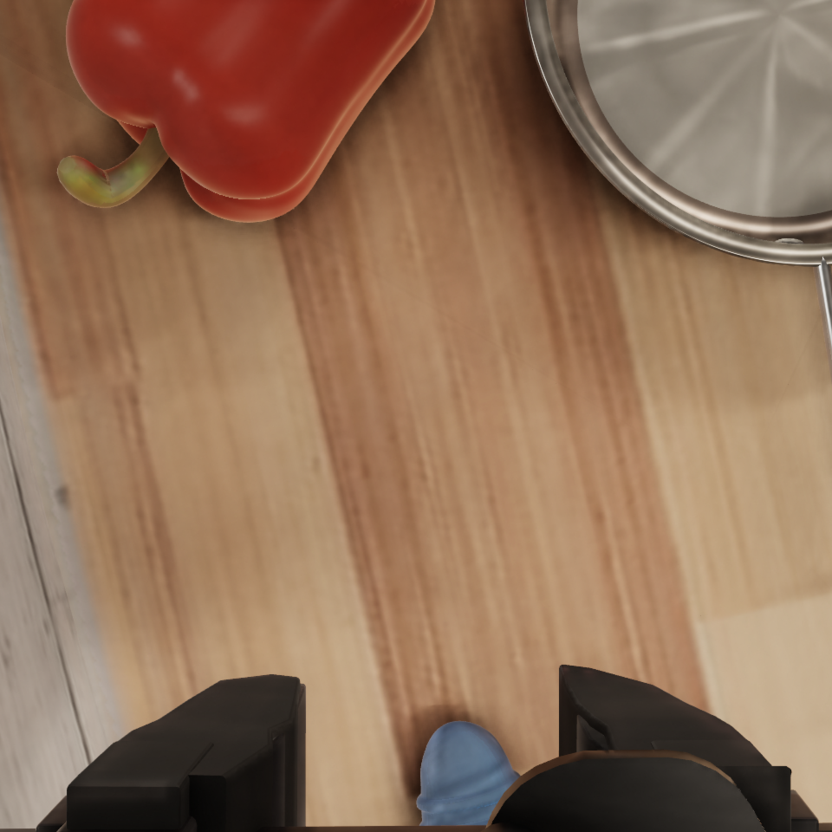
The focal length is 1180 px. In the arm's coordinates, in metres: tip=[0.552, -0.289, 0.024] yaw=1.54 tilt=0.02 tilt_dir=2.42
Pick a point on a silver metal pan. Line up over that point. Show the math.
Silver metal pan: at (680, 113)
Spot straight below the gripper: (442, 647)
Offset right in the image ~ 0.045 m
Offset up in the image ~ 0.101 m
Image right, in the arm's axes = (cos(yaw), sin(yaw)) = (cos(1.54), sin(1.54)) = (0.031, 1.000)
Image up, in the arm's axes = (-sin(yaw), cos(yaw)) = (-1.000, 0.031)
Move = offset right * image right + offset up * image up = 0.045 * (0.031, 1.000) + 0.101 * (-1.000, 0.031) = (-0.100, 0.048) m
New position = tip + move = (0.552, -0.289) + (-0.100, 0.048) = (0.452, -0.241) m
Distance to move = sqrt((-0.100)**2 + 0.048**2) = 0.111 m
Lined up before moving (within 0.02 m)? 0.111 >= 0.02, so no
